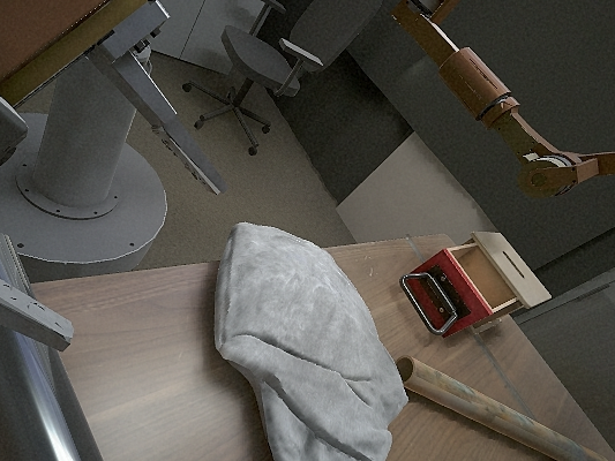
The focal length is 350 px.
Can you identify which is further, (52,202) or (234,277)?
(52,202)

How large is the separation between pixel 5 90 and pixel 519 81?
6.662ft

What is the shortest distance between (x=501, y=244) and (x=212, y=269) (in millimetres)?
569

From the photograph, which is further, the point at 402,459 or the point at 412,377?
the point at 412,377

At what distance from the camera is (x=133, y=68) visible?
12.6 centimetres

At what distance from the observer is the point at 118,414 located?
245 mm

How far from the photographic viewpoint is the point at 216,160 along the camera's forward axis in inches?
77.90

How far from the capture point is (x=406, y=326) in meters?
0.537

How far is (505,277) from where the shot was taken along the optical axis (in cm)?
60.5

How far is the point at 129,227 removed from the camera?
0.973m

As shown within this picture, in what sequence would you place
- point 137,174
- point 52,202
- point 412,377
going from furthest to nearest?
point 137,174, point 52,202, point 412,377

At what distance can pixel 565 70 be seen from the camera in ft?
5.230

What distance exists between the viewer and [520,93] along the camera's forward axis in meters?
1.702

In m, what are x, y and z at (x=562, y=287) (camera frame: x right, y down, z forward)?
(1.166, 0.264, 1.700)

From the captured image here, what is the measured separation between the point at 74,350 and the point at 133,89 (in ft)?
0.711

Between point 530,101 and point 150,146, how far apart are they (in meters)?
1.811

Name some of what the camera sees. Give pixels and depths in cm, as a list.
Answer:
- wrinkled grey cloth (324,413): 30.1 cm
- long mottled tube (465,400): 45.7 cm
- drawer (458,277): 55.4 cm
- wooden box (508,259): 66.3 cm

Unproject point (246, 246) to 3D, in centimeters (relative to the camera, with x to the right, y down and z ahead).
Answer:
(-6.4, 1.6, 35.9)
